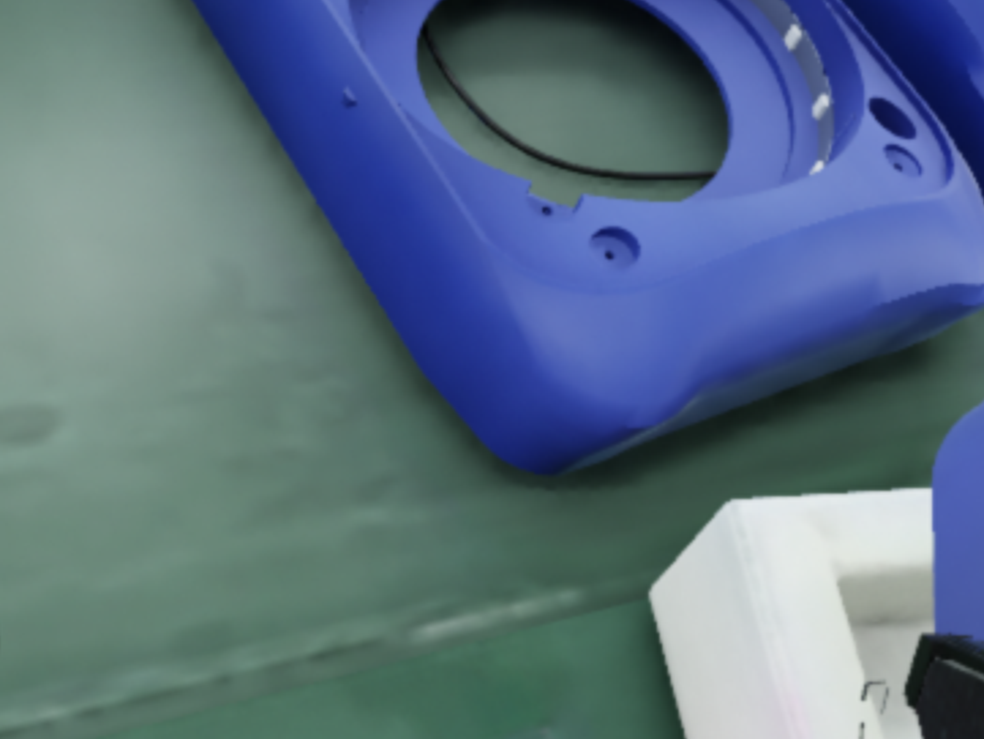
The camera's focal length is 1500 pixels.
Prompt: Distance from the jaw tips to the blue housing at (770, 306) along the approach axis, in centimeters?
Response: 26.2

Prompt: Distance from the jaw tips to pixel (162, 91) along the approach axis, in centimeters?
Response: 35.0

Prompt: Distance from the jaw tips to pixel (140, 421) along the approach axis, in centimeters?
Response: 25.2

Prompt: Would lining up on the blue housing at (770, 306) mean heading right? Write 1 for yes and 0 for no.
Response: 1

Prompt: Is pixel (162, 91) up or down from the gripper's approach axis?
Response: down

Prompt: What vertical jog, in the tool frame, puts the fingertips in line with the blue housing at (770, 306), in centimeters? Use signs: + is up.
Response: -7.5

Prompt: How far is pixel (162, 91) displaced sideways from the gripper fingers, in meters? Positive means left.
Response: 0.067

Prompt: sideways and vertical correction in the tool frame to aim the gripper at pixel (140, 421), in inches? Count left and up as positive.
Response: 2.5, -4.0

